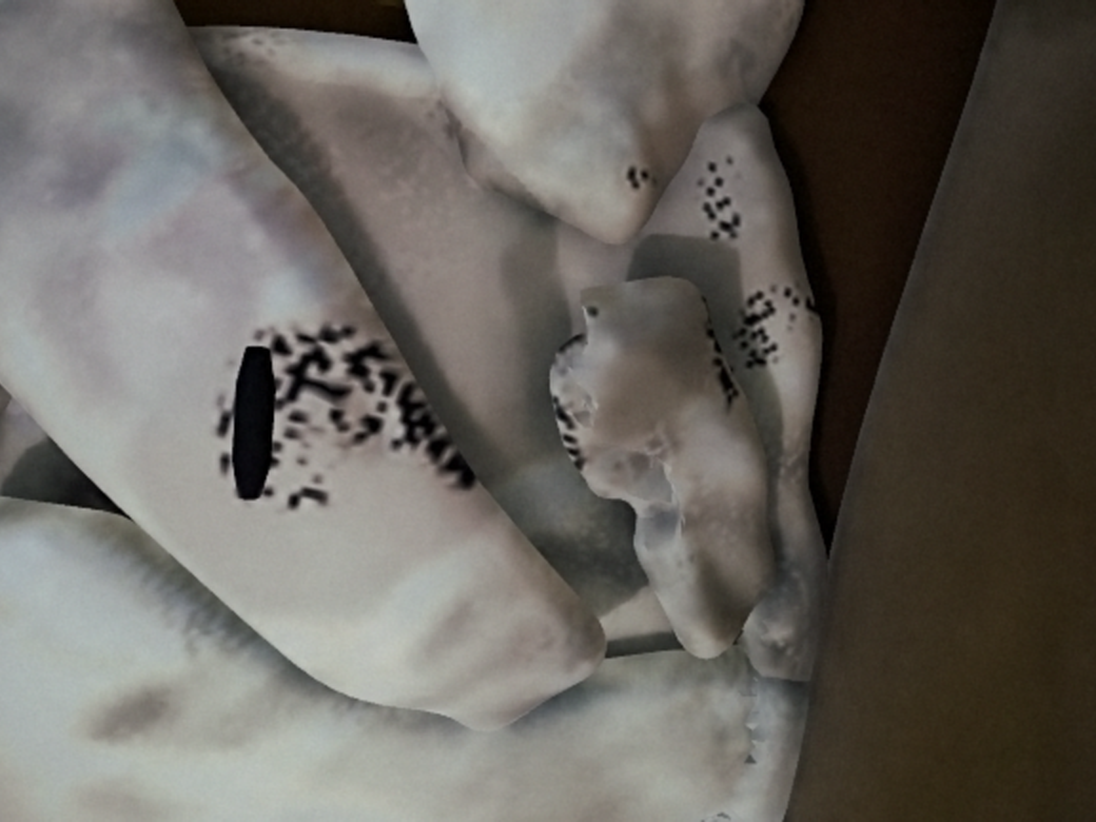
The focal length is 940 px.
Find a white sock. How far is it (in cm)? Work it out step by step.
Location: (227, 269)
Edges: (85, 474), (361, 285)
Size in the image = √((361 − 85)² + (474 − 285)²) = 335 px
Actual size ≈ 4.1 cm
Distance from the camera = focal length × actual size ÷ size in the image = 940 × 4.1 ÷ 335 = 11.5 cm
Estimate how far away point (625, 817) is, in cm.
17.2
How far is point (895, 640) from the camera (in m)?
0.140
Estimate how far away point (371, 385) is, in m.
0.117
